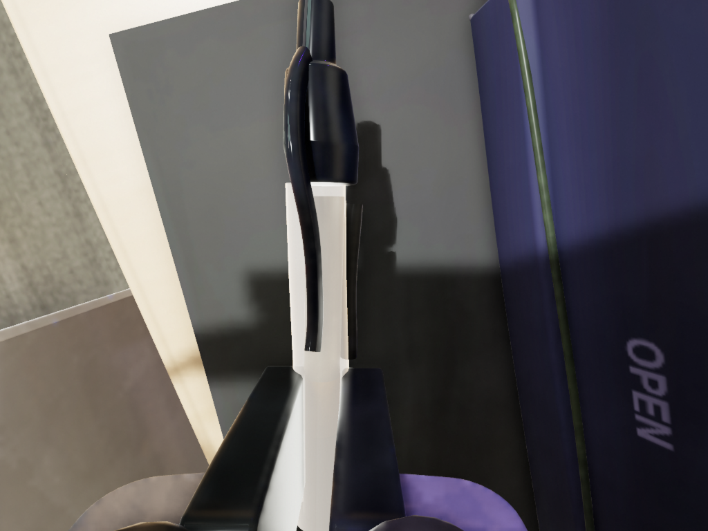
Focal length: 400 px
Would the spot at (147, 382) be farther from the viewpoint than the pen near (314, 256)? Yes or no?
Yes.
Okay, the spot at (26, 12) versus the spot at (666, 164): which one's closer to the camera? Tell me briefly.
That would be the spot at (666, 164).
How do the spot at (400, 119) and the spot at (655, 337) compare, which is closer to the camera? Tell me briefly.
The spot at (655, 337) sits closer.
